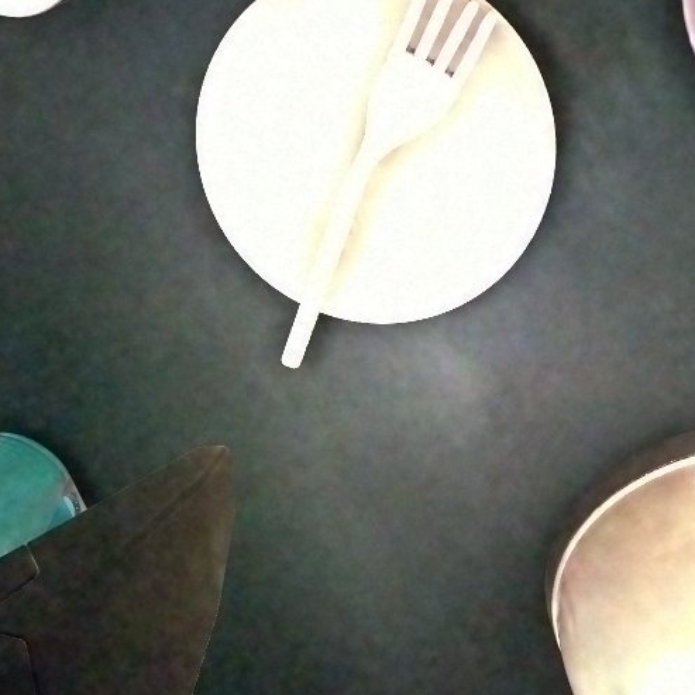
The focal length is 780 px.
Along the viewing direction, how far away is the spot at (386, 107)? Use centimetres. Answer: About 20.0 centimeters
Give me the depth of the toy fork at pixel (401, 105). Use centimetres. Answer: About 20.0 centimeters
Is the spot at (632, 320) less than 11 centimeters out from the lens? Answer: No
Depth to the spot at (55, 485), please. Use centimetres. Answer: About 26.9 centimeters
